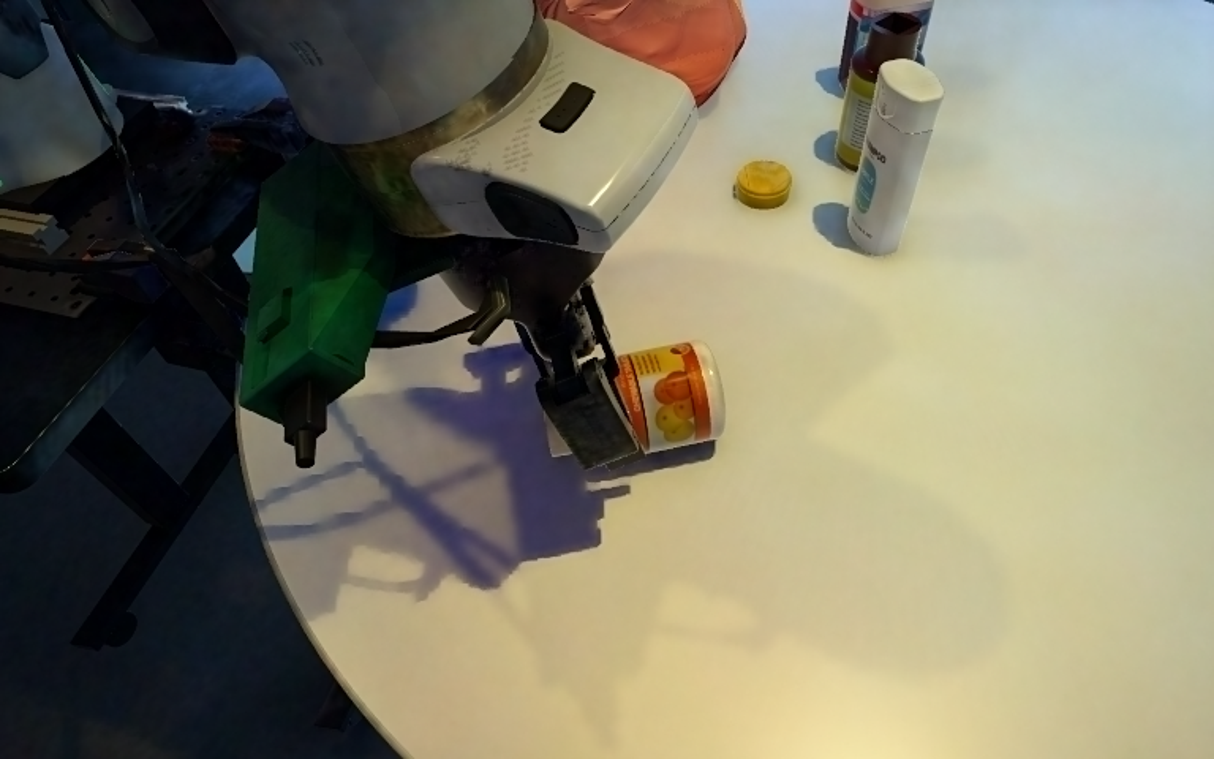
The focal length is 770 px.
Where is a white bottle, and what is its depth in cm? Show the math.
Pixel: (874, 220)
Edges: (856, 173), (914, 190)
Span in pixels = √((914 - 856)² + (190 - 173)²) = 60 px
Actual span ≈ 4.0 cm
Distance from the camera = focal length × actual span / span in pixels = 770 × 4.0 / 60 = 51.3 cm
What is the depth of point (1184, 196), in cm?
54.5
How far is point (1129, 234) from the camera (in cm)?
52.5
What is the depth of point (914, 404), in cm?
45.0
